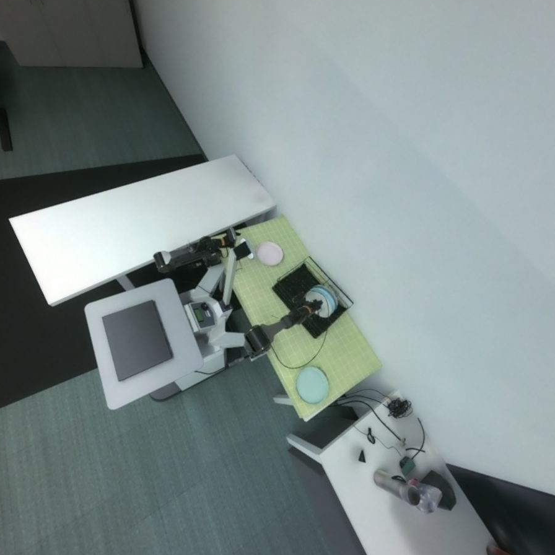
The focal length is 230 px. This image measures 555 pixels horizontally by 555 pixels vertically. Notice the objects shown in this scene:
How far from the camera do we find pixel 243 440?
1.70 metres

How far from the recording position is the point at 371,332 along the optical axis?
140.2cm

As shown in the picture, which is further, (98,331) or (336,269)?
(336,269)

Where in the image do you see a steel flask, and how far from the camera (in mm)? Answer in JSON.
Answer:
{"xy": [401, 489], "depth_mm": 983}

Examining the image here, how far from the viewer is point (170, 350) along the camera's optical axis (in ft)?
3.64

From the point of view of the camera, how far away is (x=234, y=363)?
1193mm

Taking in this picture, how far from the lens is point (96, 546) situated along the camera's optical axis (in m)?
1.30

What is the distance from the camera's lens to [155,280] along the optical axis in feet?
6.73

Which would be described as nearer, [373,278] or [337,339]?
[373,278]

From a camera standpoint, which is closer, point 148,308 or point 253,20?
point 148,308

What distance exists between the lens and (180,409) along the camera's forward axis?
168.5 centimetres

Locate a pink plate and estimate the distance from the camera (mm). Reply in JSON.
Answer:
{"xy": [272, 251], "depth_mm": 1590}

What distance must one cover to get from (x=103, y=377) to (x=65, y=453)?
99.2 cm

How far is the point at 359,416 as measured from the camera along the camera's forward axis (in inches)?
73.93

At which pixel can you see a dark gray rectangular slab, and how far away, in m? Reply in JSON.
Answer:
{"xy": [145, 337], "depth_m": 1.094}

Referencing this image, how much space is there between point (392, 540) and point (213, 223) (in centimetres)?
190.2

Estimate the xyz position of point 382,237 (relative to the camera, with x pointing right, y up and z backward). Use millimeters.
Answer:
(490, 188, -1106)

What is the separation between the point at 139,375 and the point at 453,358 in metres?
1.39

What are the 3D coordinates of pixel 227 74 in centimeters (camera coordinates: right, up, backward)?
(-38.6, 153.3, -175.1)

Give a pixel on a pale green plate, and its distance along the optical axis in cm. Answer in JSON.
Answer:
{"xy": [306, 378], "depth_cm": 126.3}

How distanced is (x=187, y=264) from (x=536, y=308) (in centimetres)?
221.7
